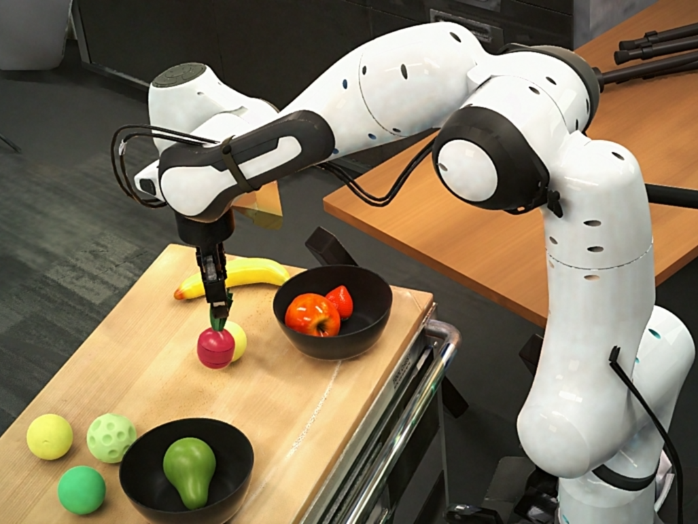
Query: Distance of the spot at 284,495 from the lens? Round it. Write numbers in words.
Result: six feet
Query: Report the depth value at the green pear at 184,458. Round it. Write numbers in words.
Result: six feet
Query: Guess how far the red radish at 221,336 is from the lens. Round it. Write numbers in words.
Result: seven feet
